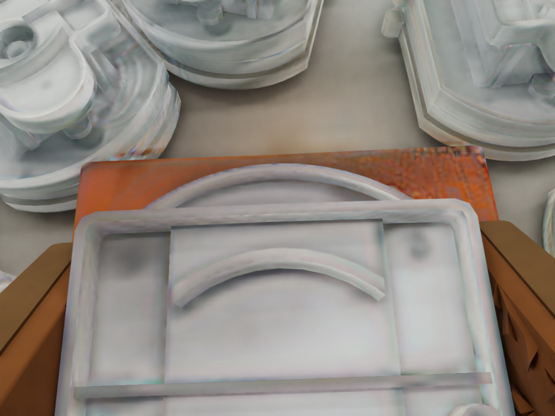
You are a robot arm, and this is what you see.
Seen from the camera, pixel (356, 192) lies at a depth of 8.3 cm.
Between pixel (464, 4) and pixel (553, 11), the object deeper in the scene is pixel (464, 4).
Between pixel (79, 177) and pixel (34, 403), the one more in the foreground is pixel (34, 403).
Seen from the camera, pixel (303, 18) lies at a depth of 13.4 cm.
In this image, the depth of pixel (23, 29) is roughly 11.4 cm.
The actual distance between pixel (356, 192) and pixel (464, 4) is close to 8.7 cm.
